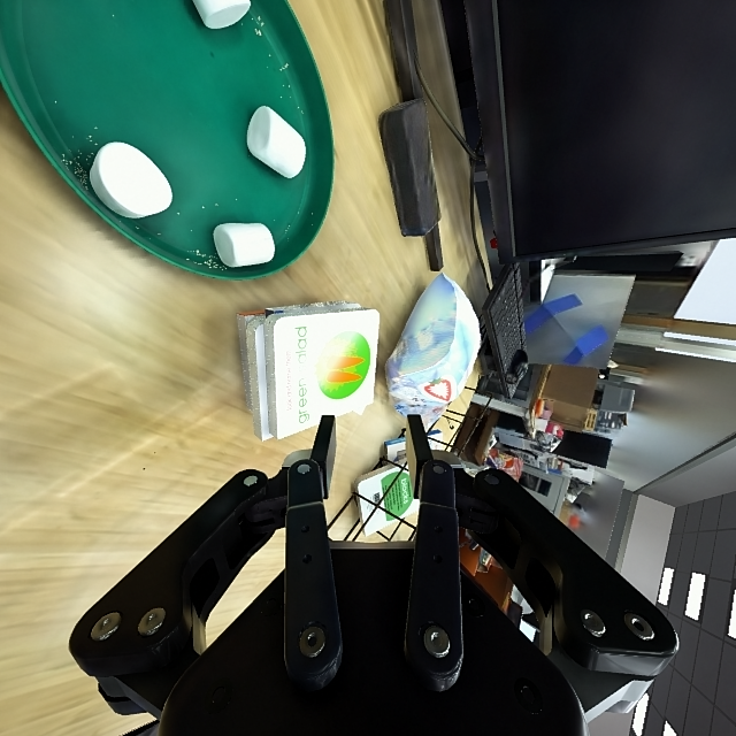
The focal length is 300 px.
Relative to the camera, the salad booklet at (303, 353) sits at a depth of two hundred twelve millimetres.
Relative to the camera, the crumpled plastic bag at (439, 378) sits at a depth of three hundred fifty-four millimetres.
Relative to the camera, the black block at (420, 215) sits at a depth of three hundred fifty millimetres.
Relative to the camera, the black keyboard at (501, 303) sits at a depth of five hundred forty-seven millimetres.
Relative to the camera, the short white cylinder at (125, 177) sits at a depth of one hundred forty-five millimetres.
